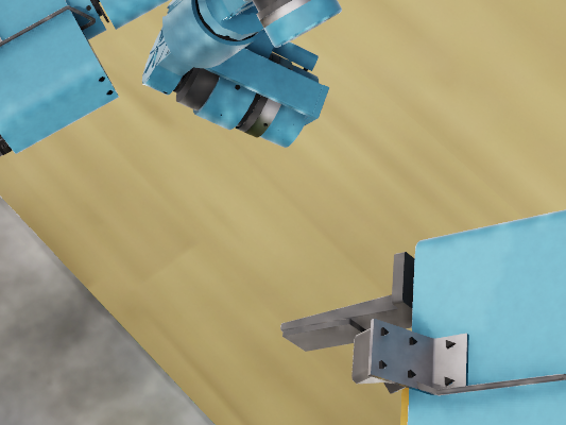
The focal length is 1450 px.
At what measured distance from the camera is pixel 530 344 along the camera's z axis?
64.0 centimetres

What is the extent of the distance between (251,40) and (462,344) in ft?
1.75

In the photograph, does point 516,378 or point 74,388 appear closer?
point 516,378

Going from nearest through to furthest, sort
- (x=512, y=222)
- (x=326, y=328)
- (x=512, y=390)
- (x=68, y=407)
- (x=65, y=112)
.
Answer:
1. (x=512, y=390)
2. (x=512, y=222)
3. (x=326, y=328)
4. (x=65, y=112)
5. (x=68, y=407)

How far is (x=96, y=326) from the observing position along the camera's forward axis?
1180mm

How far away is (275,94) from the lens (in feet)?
4.23

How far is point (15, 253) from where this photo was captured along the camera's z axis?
1.22 m

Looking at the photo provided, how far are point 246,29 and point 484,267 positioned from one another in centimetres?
48.8

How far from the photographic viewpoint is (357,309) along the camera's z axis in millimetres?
718

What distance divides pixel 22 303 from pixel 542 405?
66.0cm

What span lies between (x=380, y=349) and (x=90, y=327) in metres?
0.57

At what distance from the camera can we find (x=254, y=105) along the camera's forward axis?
1.31 metres

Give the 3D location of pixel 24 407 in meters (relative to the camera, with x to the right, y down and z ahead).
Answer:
(-0.204, 0.154, 1.144)

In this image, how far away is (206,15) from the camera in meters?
1.11

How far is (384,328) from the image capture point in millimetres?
652

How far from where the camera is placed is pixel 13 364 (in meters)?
1.17

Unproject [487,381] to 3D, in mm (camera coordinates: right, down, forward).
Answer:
(91, 75, 644)

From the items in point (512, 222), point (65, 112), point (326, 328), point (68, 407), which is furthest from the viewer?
point (68, 407)

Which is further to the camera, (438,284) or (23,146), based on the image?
(23,146)

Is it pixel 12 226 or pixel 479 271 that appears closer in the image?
pixel 479 271

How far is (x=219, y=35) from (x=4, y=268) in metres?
0.27

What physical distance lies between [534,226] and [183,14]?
54.9 cm

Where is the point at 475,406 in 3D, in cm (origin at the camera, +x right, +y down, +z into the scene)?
(8.5, 8.6, 64.3)
